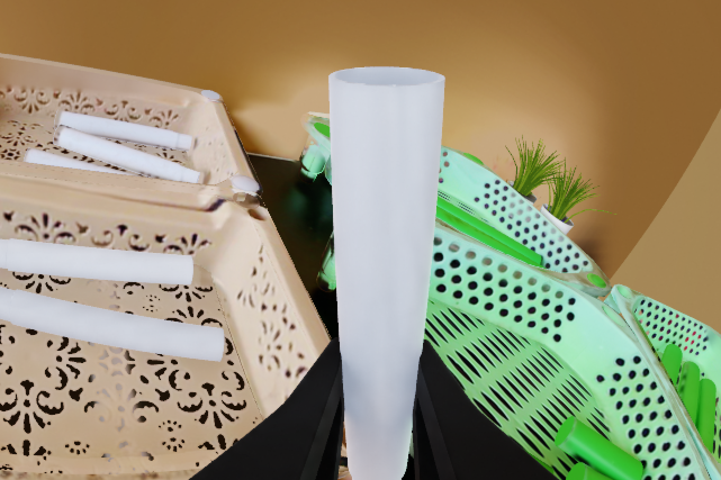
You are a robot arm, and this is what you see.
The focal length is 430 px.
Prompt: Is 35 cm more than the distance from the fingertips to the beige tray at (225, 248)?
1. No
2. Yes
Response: 2.

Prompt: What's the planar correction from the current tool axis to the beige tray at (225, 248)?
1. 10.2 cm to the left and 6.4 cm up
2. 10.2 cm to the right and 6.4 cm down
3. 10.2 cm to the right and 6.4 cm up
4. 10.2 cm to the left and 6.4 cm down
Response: 4.

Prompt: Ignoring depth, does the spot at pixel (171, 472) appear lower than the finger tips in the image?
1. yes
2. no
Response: 1.

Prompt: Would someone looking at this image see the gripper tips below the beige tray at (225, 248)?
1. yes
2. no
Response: 1.

